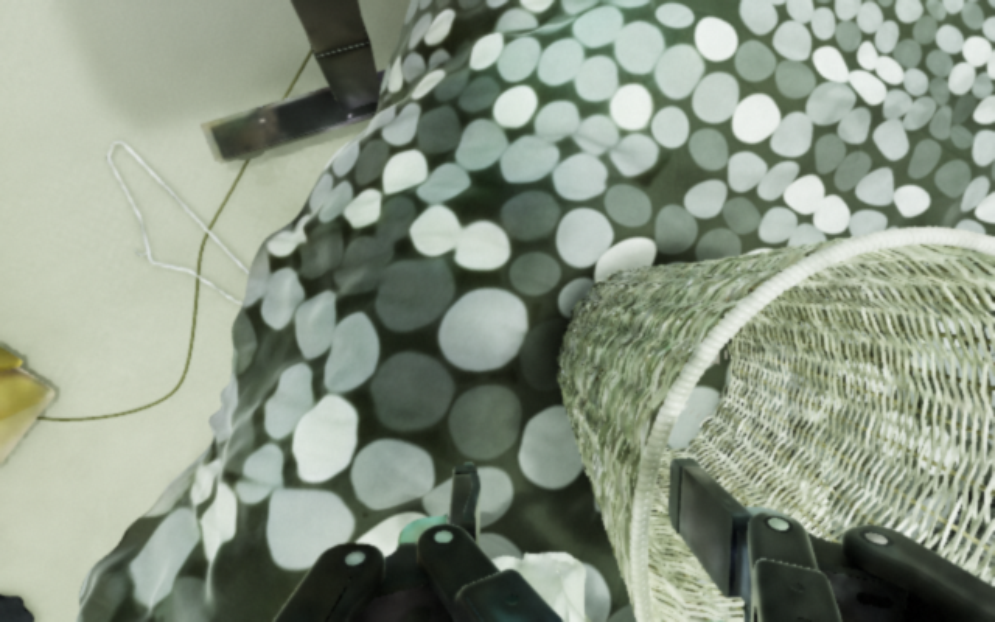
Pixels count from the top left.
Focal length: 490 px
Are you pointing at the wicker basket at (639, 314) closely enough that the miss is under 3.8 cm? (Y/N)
N
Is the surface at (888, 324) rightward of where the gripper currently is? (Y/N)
Y
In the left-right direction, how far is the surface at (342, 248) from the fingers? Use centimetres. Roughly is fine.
18 cm to the left
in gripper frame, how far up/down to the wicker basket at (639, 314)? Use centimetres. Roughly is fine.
4 cm up
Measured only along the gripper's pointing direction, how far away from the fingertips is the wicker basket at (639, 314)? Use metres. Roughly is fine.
0.15 m
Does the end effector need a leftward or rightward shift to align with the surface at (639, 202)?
right
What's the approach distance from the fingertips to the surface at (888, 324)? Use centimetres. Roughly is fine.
16 cm
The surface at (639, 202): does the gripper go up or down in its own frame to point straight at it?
up
